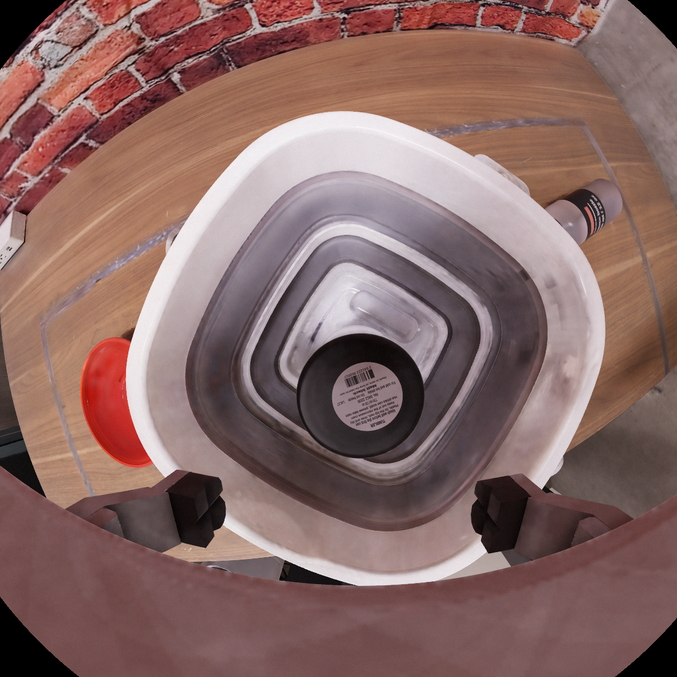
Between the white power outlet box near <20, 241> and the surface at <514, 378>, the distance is 83 centimetres.
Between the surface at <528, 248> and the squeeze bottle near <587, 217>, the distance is 24 centimetres.
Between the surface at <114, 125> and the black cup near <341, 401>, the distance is 59 centimetres.
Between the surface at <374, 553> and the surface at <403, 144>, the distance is 23 centimetres.
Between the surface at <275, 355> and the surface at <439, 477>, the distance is 19 centimetres.
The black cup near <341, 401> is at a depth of 16 centimetres.
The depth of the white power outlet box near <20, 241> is 35 centimetres.
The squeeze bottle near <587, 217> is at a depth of 25 centimetres.
